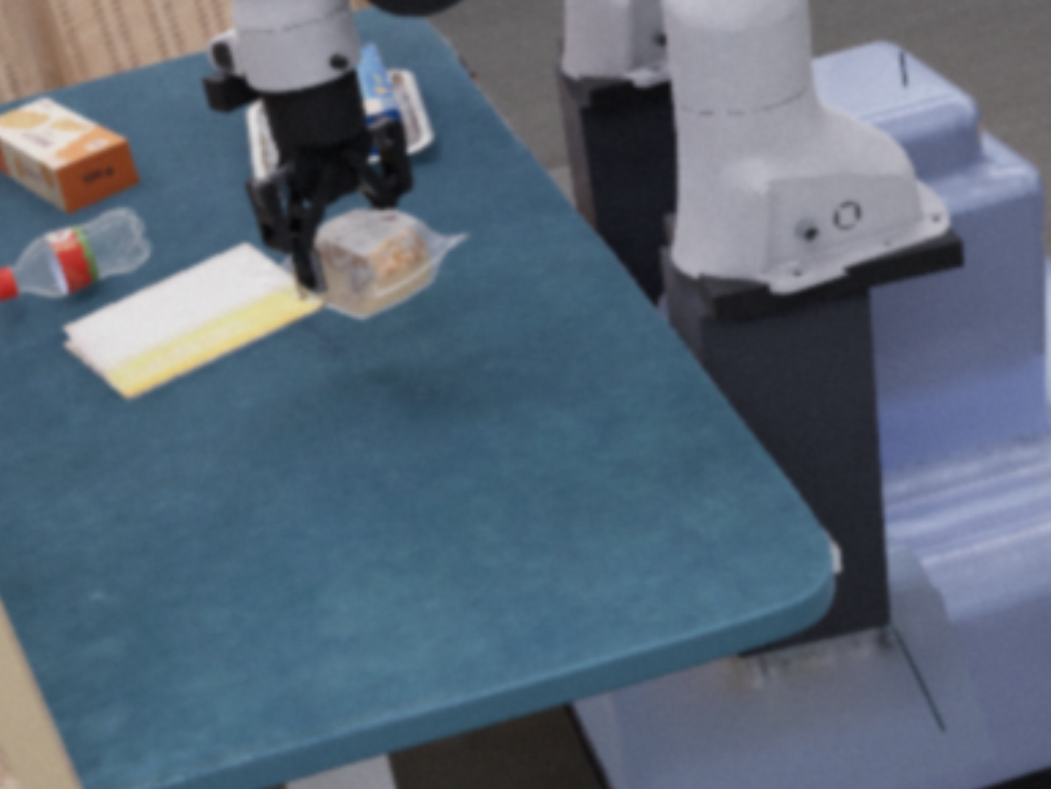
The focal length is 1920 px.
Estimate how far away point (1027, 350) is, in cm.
185.3
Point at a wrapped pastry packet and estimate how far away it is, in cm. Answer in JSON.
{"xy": [367, 268], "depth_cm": 146.2}
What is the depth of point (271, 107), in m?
1.430
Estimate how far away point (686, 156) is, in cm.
154.2
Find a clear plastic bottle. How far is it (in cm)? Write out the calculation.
Location: (107, 241)
Opposite edges: (14, 281), (141, 233)
Apparent size = √((141 − 14)² + (281 − 233)²) = 136 px
Actual size ≈ 12.7 cm
Depth = focal length × actual size ÷ apparent size = 1920 × 12.7 ÷ 136 = 179.3 cm
